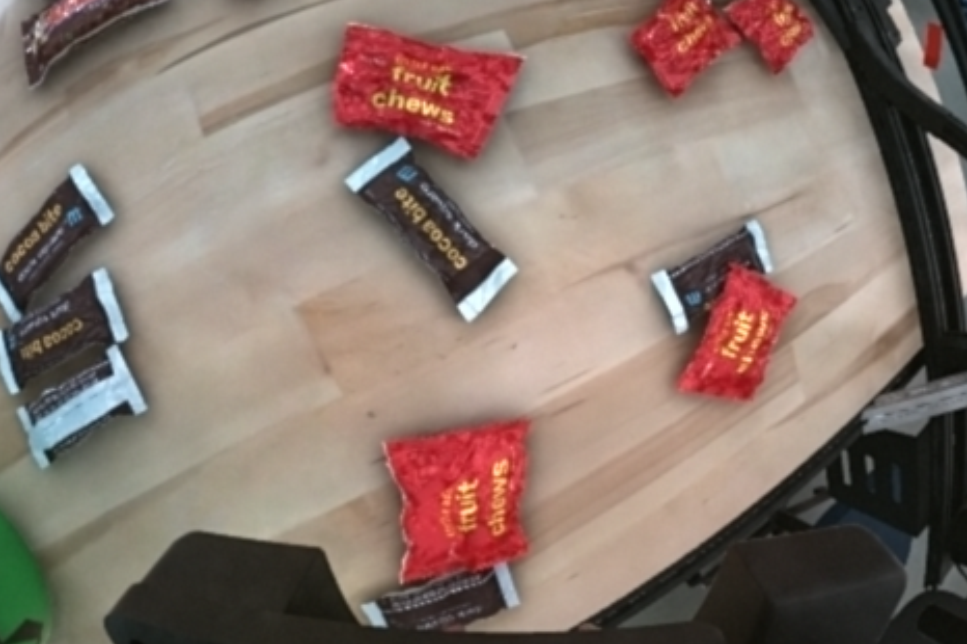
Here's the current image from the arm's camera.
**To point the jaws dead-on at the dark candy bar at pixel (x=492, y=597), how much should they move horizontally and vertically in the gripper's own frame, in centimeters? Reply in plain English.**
The alignment correction needed for the dark candy bar at pixel (x=492, y=597) in the tool frame is 1 centimeter left and 6 centimeters down.

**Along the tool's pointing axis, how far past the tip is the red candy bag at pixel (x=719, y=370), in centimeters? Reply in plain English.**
The forward distance from the fingertips along the gripper's axis to the red candy bag at pixel (x=719, y=370) is 13 centimeters.

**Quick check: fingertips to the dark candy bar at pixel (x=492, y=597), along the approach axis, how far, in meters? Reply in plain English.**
The approach-axis offset between the TCP and the dark candy bar at pixel (x=492, y=597) is 0.08 meters.

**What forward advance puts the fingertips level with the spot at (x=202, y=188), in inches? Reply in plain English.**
In the gripper's forward direction, the gap from the tips to the spot at (x=202, y=188) measures 4 inches.

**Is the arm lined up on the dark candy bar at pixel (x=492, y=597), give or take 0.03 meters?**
No.

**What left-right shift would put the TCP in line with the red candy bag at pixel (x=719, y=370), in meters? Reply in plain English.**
The side-to-side move that centers the gripper on the red candy bag at pixel (x=719, y=370) is 0.11 meters right.

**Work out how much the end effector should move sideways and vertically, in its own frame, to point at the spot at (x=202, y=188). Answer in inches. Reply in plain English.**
The sideways and vertical offset from the gripper's axis to the spot at (x=202, y=188) is 6 inches left and 6 inches up.

